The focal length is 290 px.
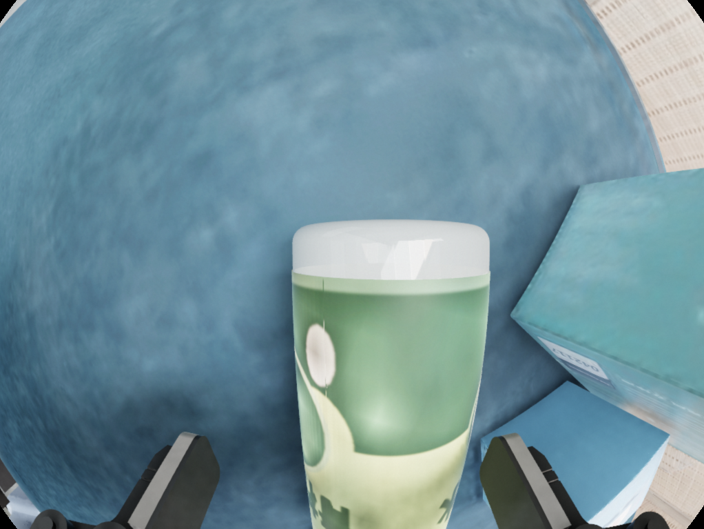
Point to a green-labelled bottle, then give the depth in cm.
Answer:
(379, 332), 6.2 cm

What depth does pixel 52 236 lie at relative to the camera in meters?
0.10

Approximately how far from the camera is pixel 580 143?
0.440 feet

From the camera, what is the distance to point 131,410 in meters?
0.11

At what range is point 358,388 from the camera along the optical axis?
6.4 cm

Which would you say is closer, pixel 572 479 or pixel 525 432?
pixel 572 479

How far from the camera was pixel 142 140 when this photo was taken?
105 mm

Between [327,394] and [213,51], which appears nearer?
[327,394]

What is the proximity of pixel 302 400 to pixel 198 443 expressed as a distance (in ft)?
0.11

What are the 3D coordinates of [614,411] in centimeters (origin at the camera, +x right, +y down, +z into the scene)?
(13.8, 7.7, 9.7)

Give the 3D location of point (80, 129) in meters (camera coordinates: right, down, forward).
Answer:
(-0.145, -0.072, 0.098)

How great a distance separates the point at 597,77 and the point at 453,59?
14.1cm

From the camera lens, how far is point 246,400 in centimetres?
11.8

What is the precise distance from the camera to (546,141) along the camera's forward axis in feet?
0.43

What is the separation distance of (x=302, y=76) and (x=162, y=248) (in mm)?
98

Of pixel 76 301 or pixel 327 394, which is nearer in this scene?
pixel 327 394

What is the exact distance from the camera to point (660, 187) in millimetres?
75

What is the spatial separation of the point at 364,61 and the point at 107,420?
0.764 feet
